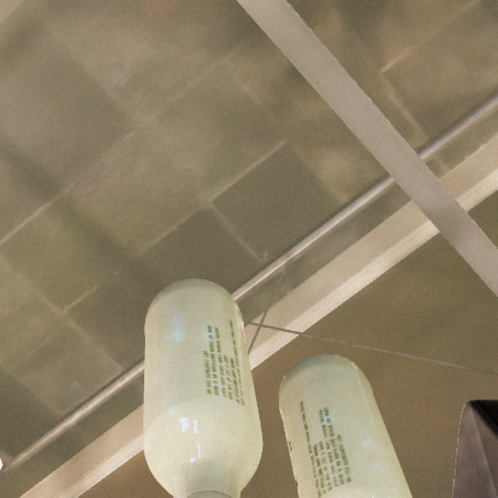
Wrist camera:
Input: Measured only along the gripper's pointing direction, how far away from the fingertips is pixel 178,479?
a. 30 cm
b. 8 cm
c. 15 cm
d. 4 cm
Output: c.
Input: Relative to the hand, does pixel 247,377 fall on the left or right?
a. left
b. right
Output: b.
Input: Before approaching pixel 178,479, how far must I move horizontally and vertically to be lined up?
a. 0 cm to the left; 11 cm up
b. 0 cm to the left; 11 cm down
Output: b.
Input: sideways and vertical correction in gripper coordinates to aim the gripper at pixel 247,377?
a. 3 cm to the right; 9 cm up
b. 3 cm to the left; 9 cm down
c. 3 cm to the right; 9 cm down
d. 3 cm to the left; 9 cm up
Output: c.
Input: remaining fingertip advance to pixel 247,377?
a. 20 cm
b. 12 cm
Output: a.
